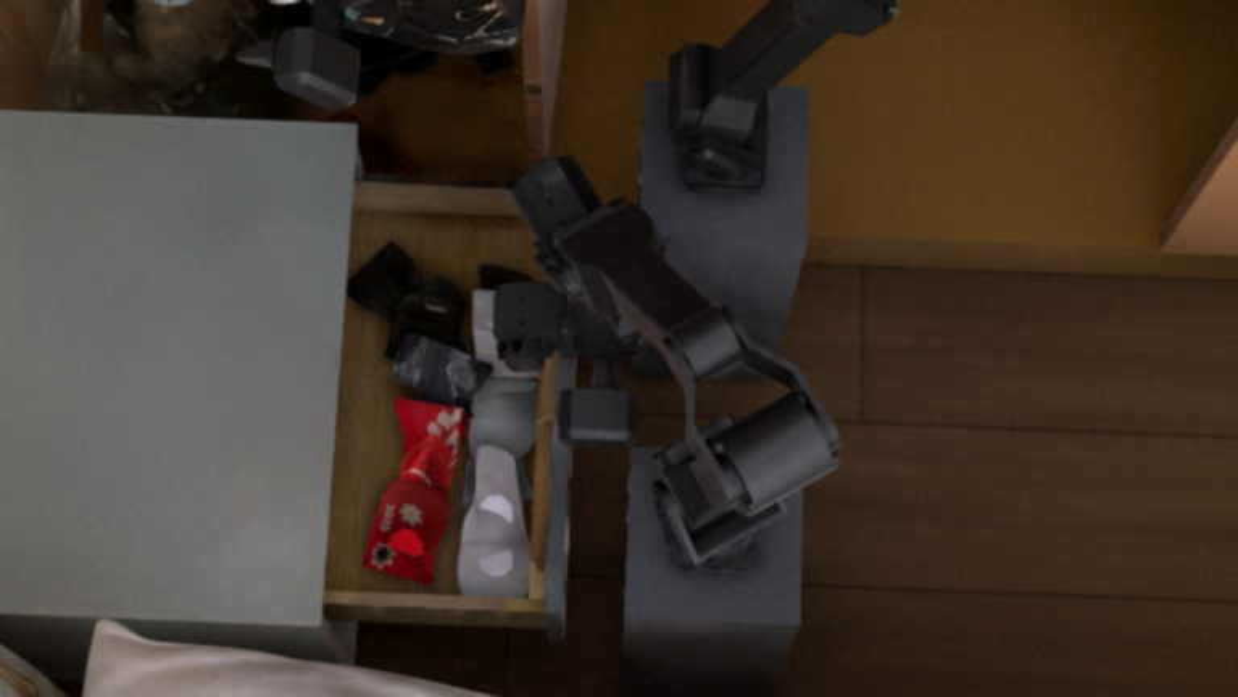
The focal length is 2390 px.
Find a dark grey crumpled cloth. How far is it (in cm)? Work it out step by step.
Pixel: (450, 383)
Opposite edges: (395, 359), (478, 391)
Span in the image = √((478 - 395)² + (391 - 359)²) = 89 px
Physical span ≈ 7.6 cm
Distance = focal length · physical span / span in the image = 2390 · 7.6 / 89 = 204.1 cm
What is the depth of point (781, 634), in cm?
194.2
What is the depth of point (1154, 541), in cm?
234.5
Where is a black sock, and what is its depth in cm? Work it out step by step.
Pixel: (384, 268)
Opposite edges: (363, 307), (411, 259)
Span in the image = √((411 - 363)² + (307 - 259)²) = 68 px
Physical span ≈ 6.0 cm
Distance = focal length · physical span / span in the image = 2390 · 6.0 / 68 = 210.9 cm
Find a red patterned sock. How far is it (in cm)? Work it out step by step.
Pixel: (436, 454)
Opposite edges: (419, 482), (433, 403)
Span in the image = √((433 - 419)² + (482 - 403)²) = 80 px
Physical span ≈ 7.0 cm
Distance = focal length · physical span / span in the image = 2390 · 7.0 / 80 = 209.1 cm
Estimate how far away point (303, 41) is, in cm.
163.8
